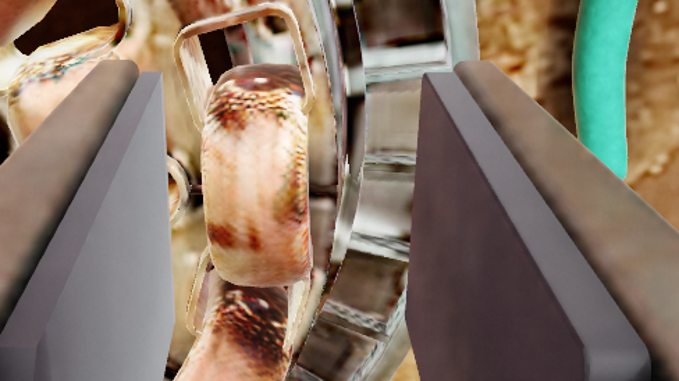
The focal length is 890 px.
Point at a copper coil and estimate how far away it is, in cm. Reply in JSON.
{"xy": [244, 120], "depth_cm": 10.7}
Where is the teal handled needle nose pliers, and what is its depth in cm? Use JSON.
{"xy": [612, 17], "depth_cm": 15.8}
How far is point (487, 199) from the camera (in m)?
0.060
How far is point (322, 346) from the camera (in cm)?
15.1
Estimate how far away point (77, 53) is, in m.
0.108
